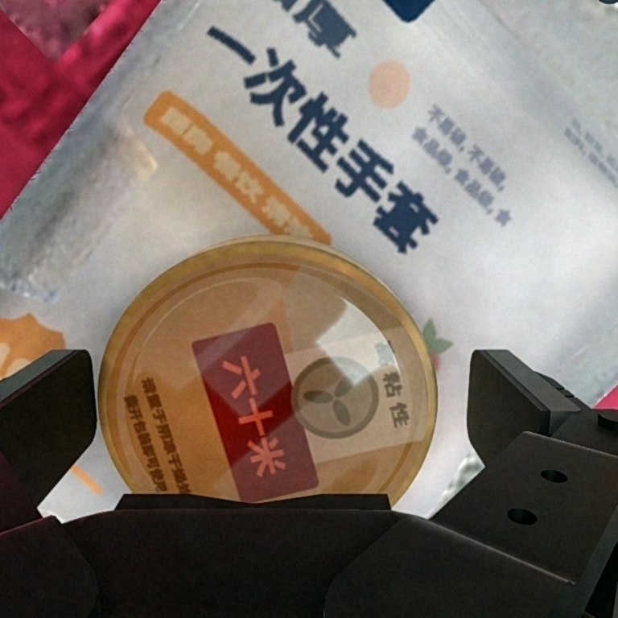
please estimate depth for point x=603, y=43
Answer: 14.2 cm.
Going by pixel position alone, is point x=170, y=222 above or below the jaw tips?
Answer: Above.
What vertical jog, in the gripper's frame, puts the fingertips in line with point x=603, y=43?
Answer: 8.2 cm up.
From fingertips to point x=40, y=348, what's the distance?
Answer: 6.8 cm.
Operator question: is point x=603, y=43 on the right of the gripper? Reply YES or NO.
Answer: YES.
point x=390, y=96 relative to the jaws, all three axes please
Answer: 2.6 cm right, then 6.7 cm up, then 1.8 cm forward.
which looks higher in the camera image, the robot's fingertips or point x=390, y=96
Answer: Point x=390, y=96.
